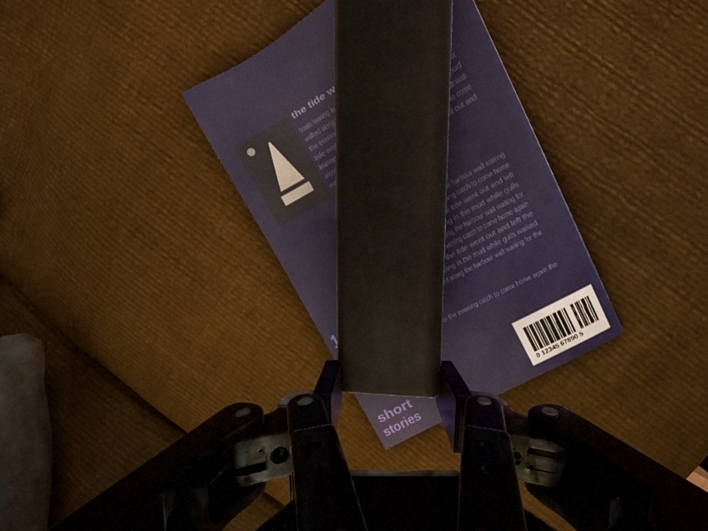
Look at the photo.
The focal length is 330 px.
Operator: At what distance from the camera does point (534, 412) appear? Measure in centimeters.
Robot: 9.6 centimetres.
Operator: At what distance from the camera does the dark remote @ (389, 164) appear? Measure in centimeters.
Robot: 13.4 centimetres.
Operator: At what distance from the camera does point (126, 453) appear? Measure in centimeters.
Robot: 24.8 centimetres.
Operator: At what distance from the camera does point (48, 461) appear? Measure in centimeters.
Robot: 23.1 centimetres.
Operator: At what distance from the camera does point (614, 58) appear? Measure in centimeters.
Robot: 17.2 centimetres.
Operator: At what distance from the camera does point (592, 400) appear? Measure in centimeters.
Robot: 18.4 centimetres.
